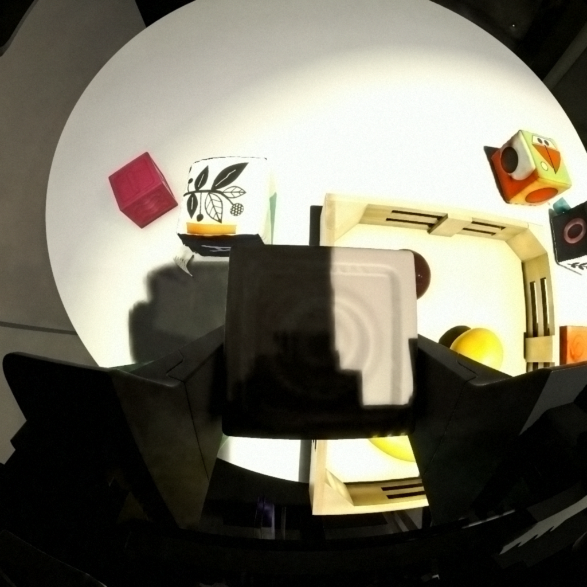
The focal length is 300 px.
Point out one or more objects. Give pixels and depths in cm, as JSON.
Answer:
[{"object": "crimson cube", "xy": [139, 176], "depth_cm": 27.3}, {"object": "grey block", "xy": [322, 320], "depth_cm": 8.0}]

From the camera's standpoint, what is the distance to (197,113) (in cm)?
34.9

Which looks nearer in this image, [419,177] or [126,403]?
[126,403]

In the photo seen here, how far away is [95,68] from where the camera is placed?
1.877 ft

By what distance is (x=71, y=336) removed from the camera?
2.503 feet

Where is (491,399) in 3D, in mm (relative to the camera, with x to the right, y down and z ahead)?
(40, 21, 50)

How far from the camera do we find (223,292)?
0.306m

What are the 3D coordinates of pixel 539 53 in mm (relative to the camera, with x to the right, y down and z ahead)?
(999, -976, 655)

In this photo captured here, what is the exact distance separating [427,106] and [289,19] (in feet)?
1.018

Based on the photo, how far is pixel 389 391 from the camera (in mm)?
76

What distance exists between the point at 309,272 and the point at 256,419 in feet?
0.138

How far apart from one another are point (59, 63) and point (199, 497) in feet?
3.044

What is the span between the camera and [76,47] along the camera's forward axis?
464mm

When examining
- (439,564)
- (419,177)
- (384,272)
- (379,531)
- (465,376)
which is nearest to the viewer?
(439,564)

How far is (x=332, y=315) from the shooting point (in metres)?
0.080

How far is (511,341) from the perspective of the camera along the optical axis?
0.968 feet

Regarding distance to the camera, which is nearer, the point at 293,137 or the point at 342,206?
the point at 342,206

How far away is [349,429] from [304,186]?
299mm
